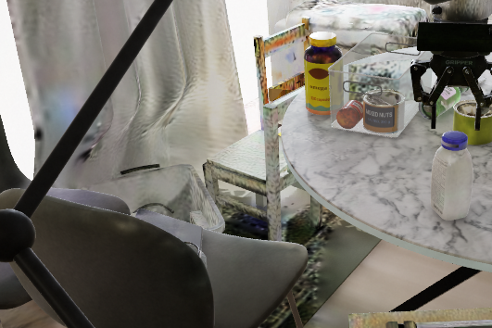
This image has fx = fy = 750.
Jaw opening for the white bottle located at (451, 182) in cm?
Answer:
approx. 7.0 cm
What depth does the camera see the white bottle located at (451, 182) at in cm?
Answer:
approx. 116.2 cm
